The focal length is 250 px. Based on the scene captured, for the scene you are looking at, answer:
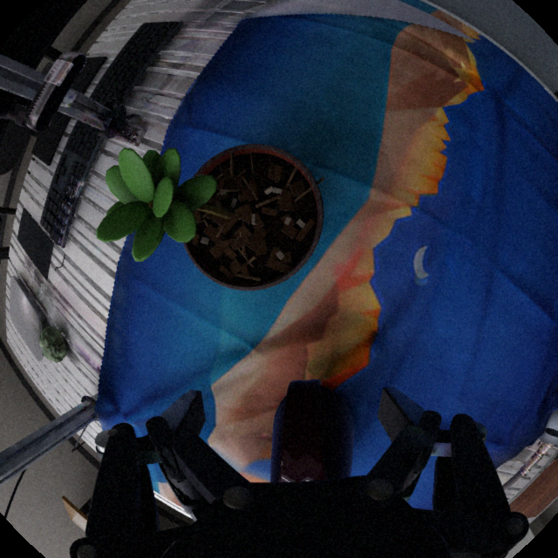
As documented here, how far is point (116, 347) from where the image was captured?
33.4 cm

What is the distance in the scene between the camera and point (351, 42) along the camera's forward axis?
0.23 m

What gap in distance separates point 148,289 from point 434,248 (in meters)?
0.36

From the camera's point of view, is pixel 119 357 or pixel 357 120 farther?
pixel 119 357

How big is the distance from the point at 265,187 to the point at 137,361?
0.32 meters

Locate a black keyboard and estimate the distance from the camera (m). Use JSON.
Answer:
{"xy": [68, 200], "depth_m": 0.310}

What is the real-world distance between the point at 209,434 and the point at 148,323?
195mm

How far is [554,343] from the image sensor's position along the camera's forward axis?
0.698 ft

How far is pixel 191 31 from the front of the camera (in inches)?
10.12

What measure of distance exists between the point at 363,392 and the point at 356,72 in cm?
41.1

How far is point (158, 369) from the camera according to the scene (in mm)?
325

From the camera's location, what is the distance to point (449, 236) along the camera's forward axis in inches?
9.59

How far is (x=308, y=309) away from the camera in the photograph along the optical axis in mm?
280

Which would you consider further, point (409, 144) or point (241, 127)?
point (241, 127)

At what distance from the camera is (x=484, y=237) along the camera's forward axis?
23.5 centimetres

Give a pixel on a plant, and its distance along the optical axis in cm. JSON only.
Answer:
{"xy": [256, 223], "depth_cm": 18.1}

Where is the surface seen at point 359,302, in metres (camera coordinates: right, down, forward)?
(0.090, 0.026, 0.270)

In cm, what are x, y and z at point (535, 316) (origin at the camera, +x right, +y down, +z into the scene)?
(38.1, 5.6, 22.8)

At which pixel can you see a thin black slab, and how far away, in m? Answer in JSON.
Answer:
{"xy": [30, 232], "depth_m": 0.353}

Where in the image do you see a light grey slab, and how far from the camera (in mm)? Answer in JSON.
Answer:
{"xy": [22, 308], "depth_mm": 363}
